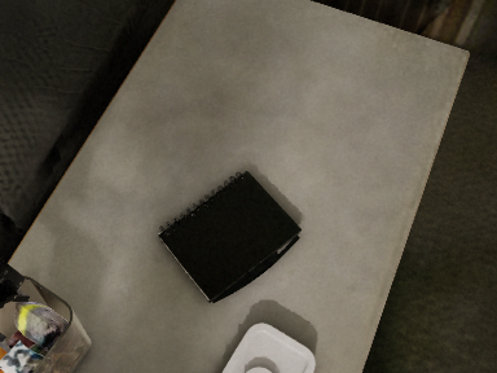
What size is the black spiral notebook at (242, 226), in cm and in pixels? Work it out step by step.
True size: about 18.0 cm
Edge pixels: (183, 270), (275, 202)
Size in pixels = sqrt((275 - 183)^2 + (270 - 202)^2) = 114 px
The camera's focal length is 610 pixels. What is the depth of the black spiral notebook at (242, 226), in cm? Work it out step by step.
Depth = focal length * true size / size in pixels = 610 * 18.0 / 114 = 96.3 cm
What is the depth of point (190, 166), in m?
1.027
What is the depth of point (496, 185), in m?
1.493
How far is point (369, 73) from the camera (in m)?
1.109
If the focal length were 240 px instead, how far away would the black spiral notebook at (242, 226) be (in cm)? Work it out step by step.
Depth = focal length * true size / size in pixels = 240 * 18.0 / 114 = 37.9 cm
